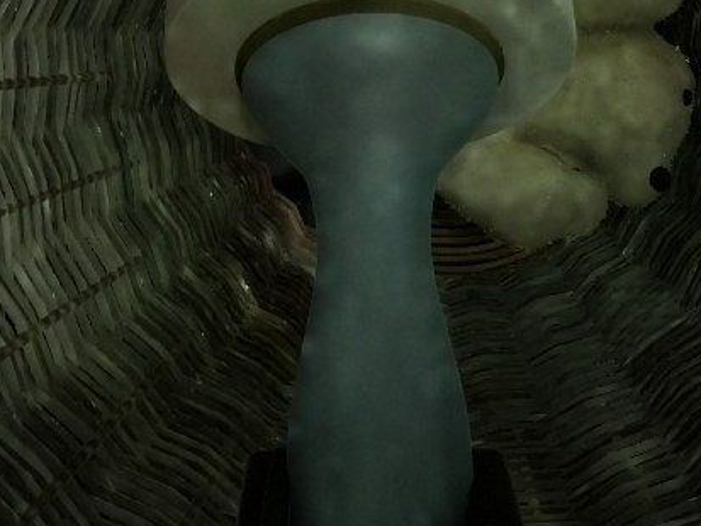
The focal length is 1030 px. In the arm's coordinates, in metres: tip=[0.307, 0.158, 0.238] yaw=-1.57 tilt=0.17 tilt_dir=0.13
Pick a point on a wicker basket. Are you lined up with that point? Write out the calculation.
Wicker basket: pixel (128, 180)
Going straight down, the gripper lands at: (372, 213)
Gap right in the picture ~ -0.084 m
Gap up in the picture ~ 0.026 m
Picture right, in the arm's axes = (cos(yaw), sin(yaw)) = (cos(-1.57), sin(-1.57)) = (0.001, -1.000)
Picture up, in the arm's axes = (-sin(yaw), cos(yaw)) = (1.000, 0.001)
Move = gap right * picture right + gap up * picture up = -0.084 * (0.001, -1.000) + 0.026 * (1.000, 0.001) = (0.026, 0.084) m
Target = tip + move = (0.307, 0.158) + (0.026, 0.084) = (0.333, 0.242) m
Distance to move = sqrt(0.026**2 + 0.084**2) = 0.088 m
Lined up (within 0.02 m)? 0.088 >= 0.02, so no
